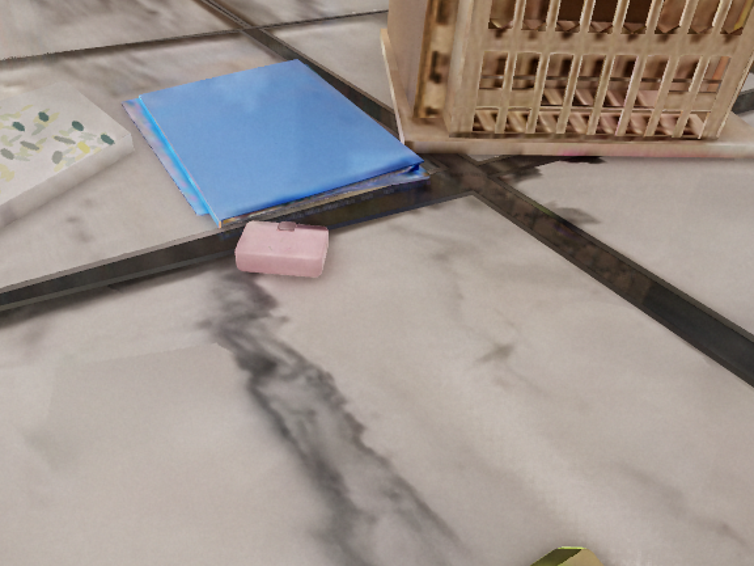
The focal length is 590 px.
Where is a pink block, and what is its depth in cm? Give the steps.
Position in the image: (280, 246)
Opposite edges: (236, 243), (326, 251)
Apparent size = √((326 − 236)² + (251 − 243)²) = 90 px
Physical size ≈ 7.0 cm
Distance = focal length × physical size / apparent size = 590 × 7.0 / 90 = 45.9 cm
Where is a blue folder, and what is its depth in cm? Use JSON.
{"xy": [217, 130], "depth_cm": 63.8}
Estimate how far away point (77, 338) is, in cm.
40.0
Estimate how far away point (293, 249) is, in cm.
45.0
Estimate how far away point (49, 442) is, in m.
0.34
